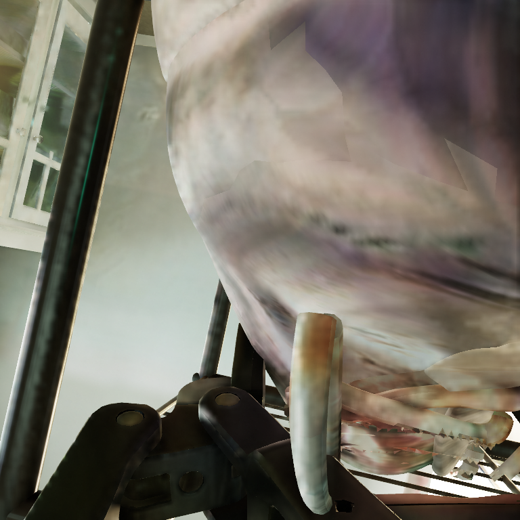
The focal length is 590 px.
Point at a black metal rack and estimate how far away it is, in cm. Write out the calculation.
Position in the image: (36, 345)
Opposite edges: (42, 252), (87, 262)
Size in the image = sqrt((87 - 42)^2 + (262 - 252)^2) = 46 px
True size ≈ 1.4 cm
Distance = focal length * true size / size in the image = 590 * 1.4 / 46 = 18.0 cm
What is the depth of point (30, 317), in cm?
18.0
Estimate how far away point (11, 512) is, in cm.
17.7
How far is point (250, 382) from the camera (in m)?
0.128
